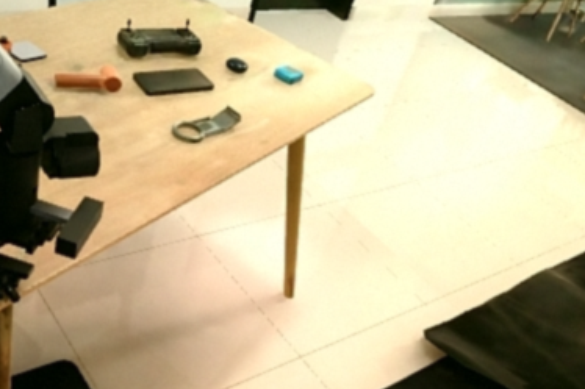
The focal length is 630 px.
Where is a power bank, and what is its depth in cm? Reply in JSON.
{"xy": [185, 83], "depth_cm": 137.1}
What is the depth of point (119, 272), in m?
2.010
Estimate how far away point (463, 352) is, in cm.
203.2
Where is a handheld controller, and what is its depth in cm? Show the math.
Location: (172, 38)
Edges: (115, 38), (198, 38)
Apparent size = 198 − 115 = 83 px
Physical size ≈ 19.7 cm
Distance = focal length × physical size / apparent size = 630 × 19.7 / 83 = 149.5 cm
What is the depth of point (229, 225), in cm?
232.3
